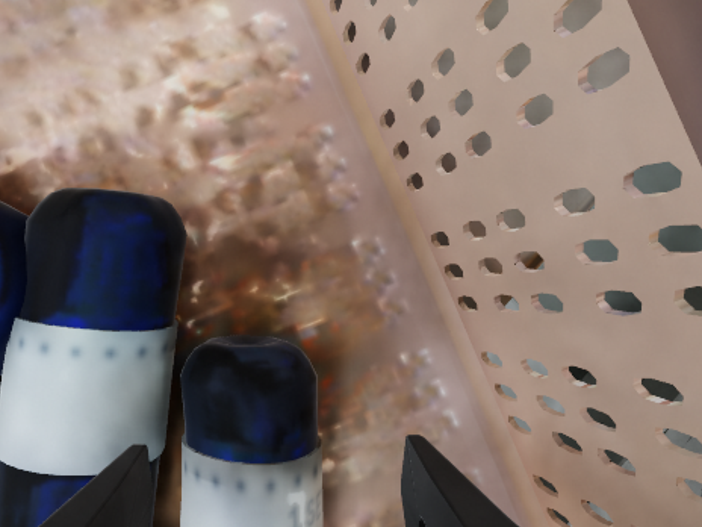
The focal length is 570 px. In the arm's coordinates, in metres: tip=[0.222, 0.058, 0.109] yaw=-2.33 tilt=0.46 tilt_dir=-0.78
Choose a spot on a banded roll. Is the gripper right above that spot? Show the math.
Banded roll: at (226, 455)
Going straight down, the gripper lands at: (277, 440)
Error right in the picture ≈ -0.012 m
Error up in the picture ≈ -0.003 m
Picture right, in the arm's axes = (cos(yaw), sin(yaw)) = (cos(-2.33), sin(-2.33)) = (-0.688, -0.725)
Picture up, in the arm's axes = (-sin(yaw), cos(yaw)) = (0.725, -0.688)
Move = error right · picture right + error up · picture up = -0.012 · (-0.688, -0.725) + (-0.003) · (0.725, -0.688) = (0.006, 0.011) m
Goal = tip + move = (0.222, 0.058) + (0.006, 0.011) = (0.228, 0.069) m
Distance to move = √(0.006² + 0.011²) = 0.013 m
Lined up (within 0.02 m)? 0.013 < 0.02, so yes
